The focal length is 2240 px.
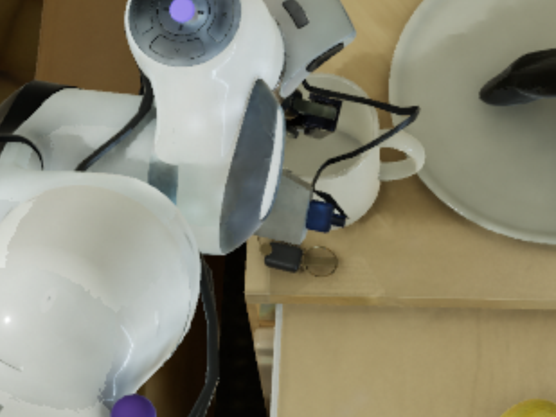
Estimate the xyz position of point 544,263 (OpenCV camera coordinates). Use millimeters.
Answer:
(207, 43, 1733)

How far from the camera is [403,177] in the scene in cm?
172.2

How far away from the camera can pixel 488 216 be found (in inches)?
68.51

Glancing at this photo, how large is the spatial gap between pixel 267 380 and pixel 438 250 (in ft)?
0.69

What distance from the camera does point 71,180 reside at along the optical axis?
1171mm

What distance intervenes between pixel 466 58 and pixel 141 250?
745 millimetres

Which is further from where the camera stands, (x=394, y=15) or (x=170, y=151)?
(x=394, y=15)

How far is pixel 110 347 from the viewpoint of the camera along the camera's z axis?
106.1 cm

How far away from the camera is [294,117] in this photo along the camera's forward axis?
1.58 m

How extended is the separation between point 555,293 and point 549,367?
2.38 inches

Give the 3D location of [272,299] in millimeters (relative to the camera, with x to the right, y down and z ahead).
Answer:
(-4, 71, 1744)

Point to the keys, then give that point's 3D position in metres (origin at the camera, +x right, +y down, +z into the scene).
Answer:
(278, 256), at (0.000, 0.037, 1.735)

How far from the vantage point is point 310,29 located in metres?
1.48

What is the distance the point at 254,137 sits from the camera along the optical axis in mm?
1372

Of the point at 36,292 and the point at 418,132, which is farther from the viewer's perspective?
the point at 418,132

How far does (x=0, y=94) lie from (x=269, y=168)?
741 mm

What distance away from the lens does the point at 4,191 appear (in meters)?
1.21
